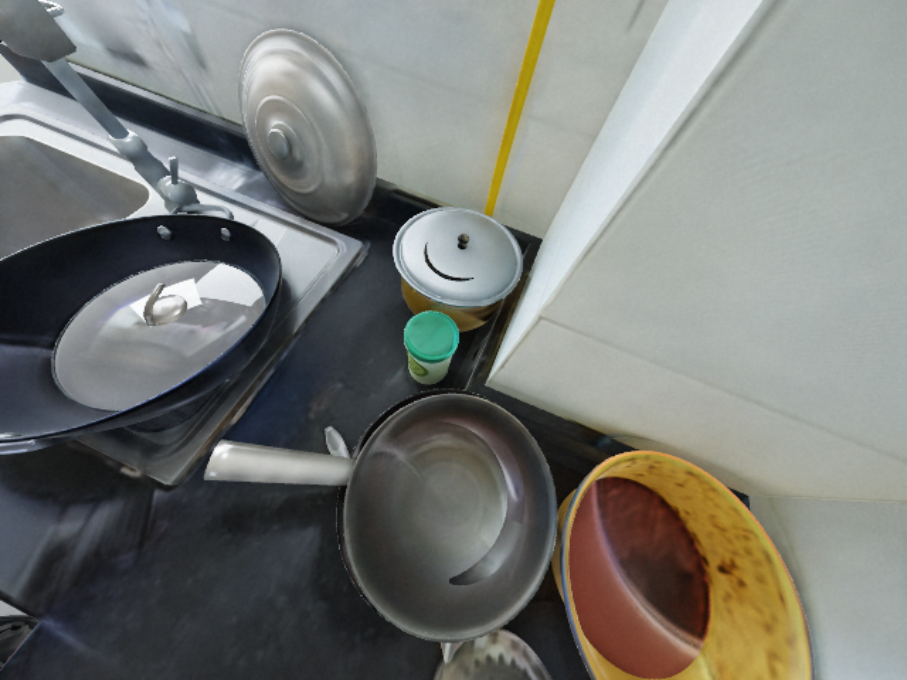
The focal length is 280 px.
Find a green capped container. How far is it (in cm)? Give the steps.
Location: (438, 373)
Edge pixels: (408, 367), (447, 370)
Size in the image = sqrt((447 - 408)^2 + (370 - 367)^2) = 39 px
Real size: about 5.0 cm
Depth = focal length * real size / size in the image = 280 * 5.0 / 39 = 35.9 cm
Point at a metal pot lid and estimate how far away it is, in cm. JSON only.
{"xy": [301, 156], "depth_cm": 38.5}
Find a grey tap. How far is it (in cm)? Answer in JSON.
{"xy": [30, 29], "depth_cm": 27.0}
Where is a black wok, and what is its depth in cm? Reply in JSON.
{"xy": [33, 421], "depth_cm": 28.2}
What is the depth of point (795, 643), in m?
0.22
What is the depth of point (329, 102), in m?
0.35
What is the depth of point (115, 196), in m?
0.56
